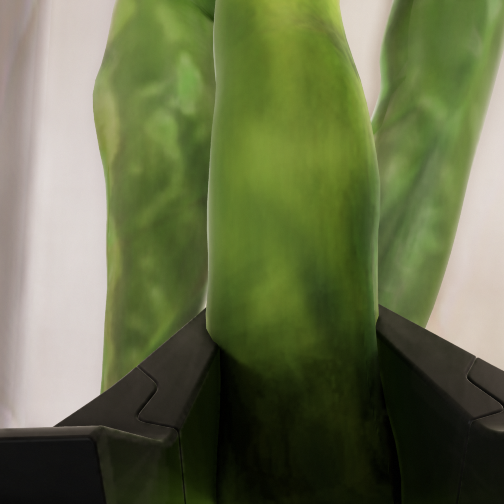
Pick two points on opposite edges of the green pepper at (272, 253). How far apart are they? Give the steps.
Actual size ≈ 2.8 cm
Endpoints: (207, 257), (377, 247)
Size in pixels = √((377 − 207)² + (257 − 247)²) = 170 px
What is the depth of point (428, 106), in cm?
14.9
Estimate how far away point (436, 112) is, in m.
0.148
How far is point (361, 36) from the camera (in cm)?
18.1
